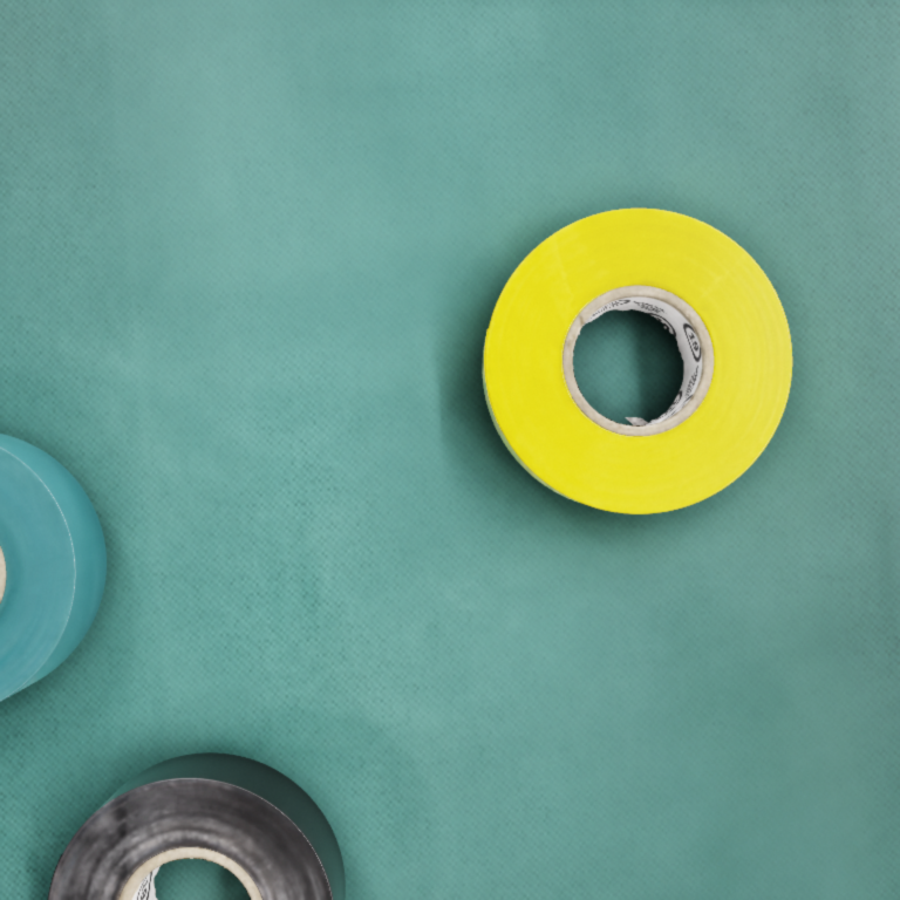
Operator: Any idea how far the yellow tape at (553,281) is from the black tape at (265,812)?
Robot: roughly 0.147 m
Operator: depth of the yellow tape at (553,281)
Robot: roughly 0.226 m
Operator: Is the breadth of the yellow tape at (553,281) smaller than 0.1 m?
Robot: yes
